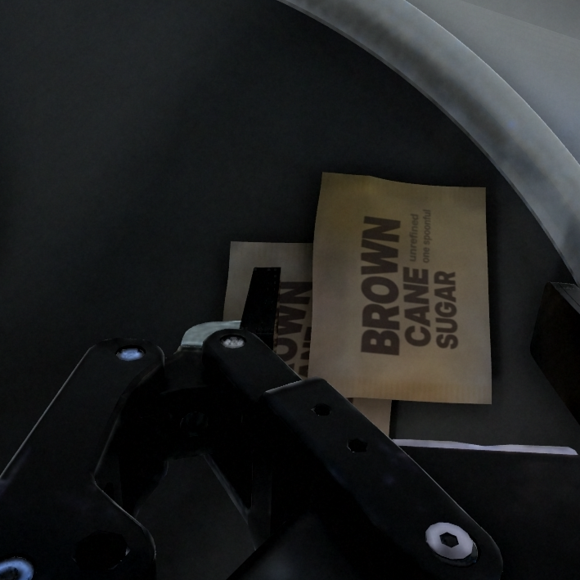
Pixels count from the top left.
If I'm looking through this camera, how far away is the sugar packet located at [388, 280]? Reply in plain English.
=> From the viewpoint of this photo, the sugar packet located at [388, 280] is 176 millimeters away.
Who's farther from the camera here, pixel [578, 324] or pixel [486, 121]? Reply in plain English.
=> Between pixel [578, 324] and pixel [486, 121], the one lying at greater depth is pixel [486, 121].
depth of pixel [38, 316]
Reply in plain English.
=> Seen from the camera, pixel [38, 316] lies at a depth of 190 millimeters.
